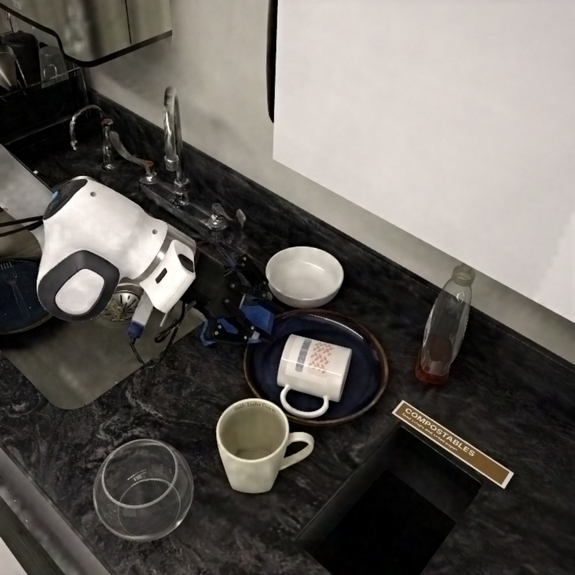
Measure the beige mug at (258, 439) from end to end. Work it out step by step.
Actual size ≈ 10.4 cm
Edge pixels: (225, 470), (285, 415)
Apparent size = √((285 - 225)² + (470 - 415)²) = 81 px
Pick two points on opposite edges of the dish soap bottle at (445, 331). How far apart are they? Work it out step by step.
Actual size ≈ 5.9 cm
Edge pixels: (426, 326), (464, 336)
Apparent size = √((464 - 426)² + (336 - 326)²) = 39 px
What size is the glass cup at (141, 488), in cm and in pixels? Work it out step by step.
Actual size ≈ 12.1 cm
Edge pixels: (108, 455), (178, 525)
Apparent size = √((178 - 108)² + (525 - 455)²) = 99 px
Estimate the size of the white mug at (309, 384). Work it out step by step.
Actual size ≈ 11.5 cm
Edge pixels: (301, 417), (320, 341)
Apparent size = √((320 - 301)² + (417 - 341)²) = 78 px
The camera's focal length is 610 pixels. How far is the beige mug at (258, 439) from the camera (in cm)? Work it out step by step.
Depth = focal length · actual size / apparent size = 610 · 10.4 / 81 = 78.3 cm
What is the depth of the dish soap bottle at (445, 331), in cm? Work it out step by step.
Depth = focal length · actual size / apparent size = 610 · 5.9 / 39 = 92.3 cm
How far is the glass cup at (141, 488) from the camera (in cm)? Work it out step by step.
Depth = focal length · actual size / apparent size = 610 · 12.1 / 99 = 74.6 cm
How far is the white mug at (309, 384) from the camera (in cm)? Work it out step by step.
Depth = focal length · actual size / apparent size = 610 · 11.5 / 78 = 89.9 cm
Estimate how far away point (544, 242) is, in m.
0.44
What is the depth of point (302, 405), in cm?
92.2
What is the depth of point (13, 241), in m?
1.31
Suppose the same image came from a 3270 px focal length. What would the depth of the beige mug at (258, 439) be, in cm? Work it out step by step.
Depth = focal length · actual size / apparent size = 3270 · 10.4 / 81 = 419.9 cm
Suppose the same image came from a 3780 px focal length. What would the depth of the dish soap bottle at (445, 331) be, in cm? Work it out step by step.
Depth = focal length · actual size / apparent size = 3780 · 5.9 / 39 = 571.8 cm
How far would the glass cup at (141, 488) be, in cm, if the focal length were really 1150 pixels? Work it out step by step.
Depth = focal length · actual size / apparent size = 1150 · 12.1 / 99 = 140.6 cm
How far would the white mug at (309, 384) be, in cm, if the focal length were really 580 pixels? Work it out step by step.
Depth = focal length · actual size / apparent size = 580 · 11.5 / 78 = 85.5 cm
